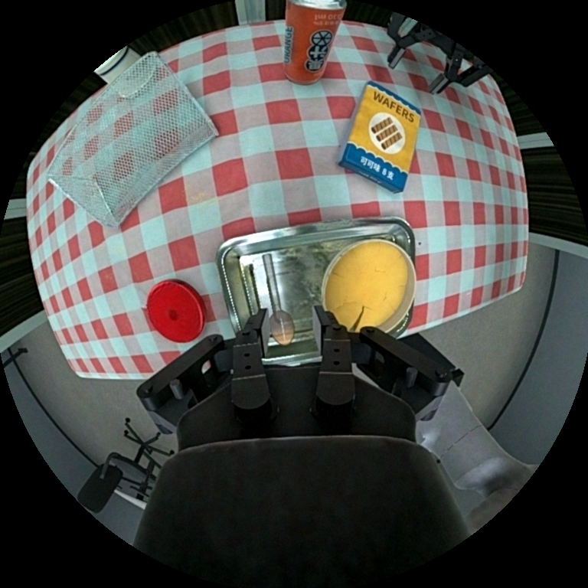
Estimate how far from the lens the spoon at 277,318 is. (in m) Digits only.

0.279

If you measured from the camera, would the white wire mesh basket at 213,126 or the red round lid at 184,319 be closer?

white wire mesh basket

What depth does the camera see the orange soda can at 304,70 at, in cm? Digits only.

14.4

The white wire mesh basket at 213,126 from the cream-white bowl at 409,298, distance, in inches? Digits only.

12.4

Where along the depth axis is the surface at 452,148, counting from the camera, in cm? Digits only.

21.0

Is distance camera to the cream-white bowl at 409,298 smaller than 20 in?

yep

